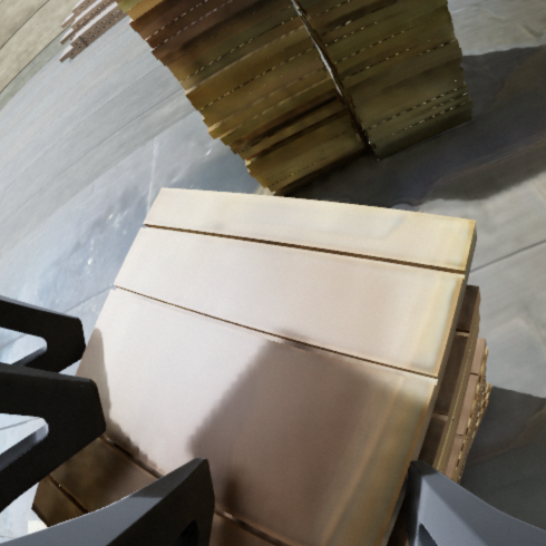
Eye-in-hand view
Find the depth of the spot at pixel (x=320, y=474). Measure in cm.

9.1 cm

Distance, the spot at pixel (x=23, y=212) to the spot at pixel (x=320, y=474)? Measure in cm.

107.0 cm

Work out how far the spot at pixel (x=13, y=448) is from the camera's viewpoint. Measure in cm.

8.8 cm

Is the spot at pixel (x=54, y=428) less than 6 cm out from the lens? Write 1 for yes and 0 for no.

0

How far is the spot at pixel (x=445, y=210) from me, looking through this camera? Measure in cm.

37.5 cm

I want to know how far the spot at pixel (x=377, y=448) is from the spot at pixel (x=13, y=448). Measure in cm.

8.9 cm

